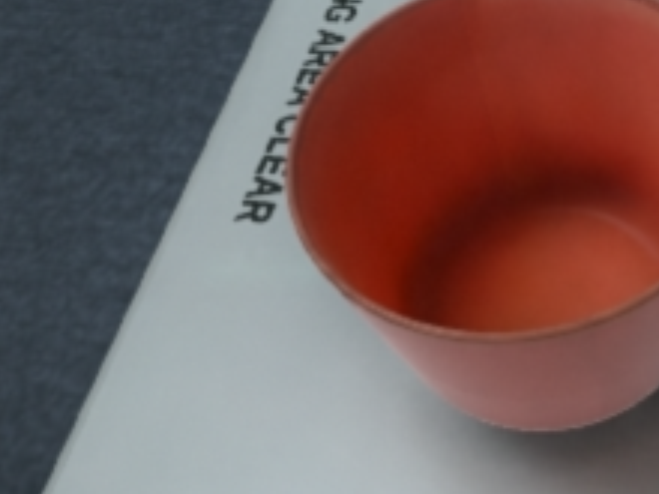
> The orange cup at (546, 166) is how far from the camera? Answer in centimeters.
Approximately 16.8 centimetres.
> The spot at (603, 172) is how far from the camera? Answer in centimeters.
Approximately 16.4 centimetres.
> The spot at (241, 88) is how far from the camera? Answer in centimeters.
Approximately 20.6 centimetres.
> The spot at (226, 22) is how far from the camera? Answer in centimeters.
Approximately 134.5 centimetres.
> The spot at (169, 471) is how far from the camera? Answer in centimeters.
Approximately 16.4 centimetres.
> The spot at (205, 184) is how far from the camera? Answer in centimeters.
Approximately 19.4 centimetres.
> How far away does the spot at (492, 1) sit from the point where this was shot? Answer in centimeters.
Approximately 14.6 centimetres.
> Please compute the straight-line distance between the spot at (205, 184) and the spot at (226, 22). Answer in centimeters.
Approximately 118.6 centimetres.
